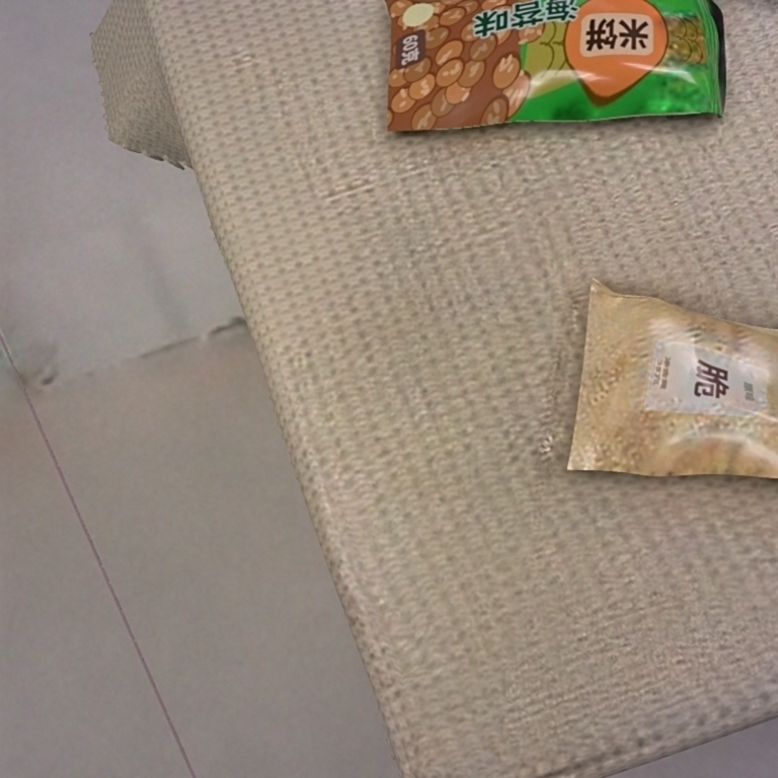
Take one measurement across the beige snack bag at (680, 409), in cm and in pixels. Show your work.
Real span ≈ 9.5 cm
Edges: (672, 476), (693, 312)
Span in pixels = √((693 - 672)² + (476 - 312)²) = 165 px
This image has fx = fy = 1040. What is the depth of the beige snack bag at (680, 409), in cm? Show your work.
Depth = focal length · real span / span in pixels = 1040 · 9.5 / 165 = 59.9 cm
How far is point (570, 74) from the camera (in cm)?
63.7
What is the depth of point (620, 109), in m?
0.644
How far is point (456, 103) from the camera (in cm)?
64.9
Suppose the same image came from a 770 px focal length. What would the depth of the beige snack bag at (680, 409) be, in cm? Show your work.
Depth = focal length · real span / span in pixels = 770 · 9.5 / 165 = 44.3 cm
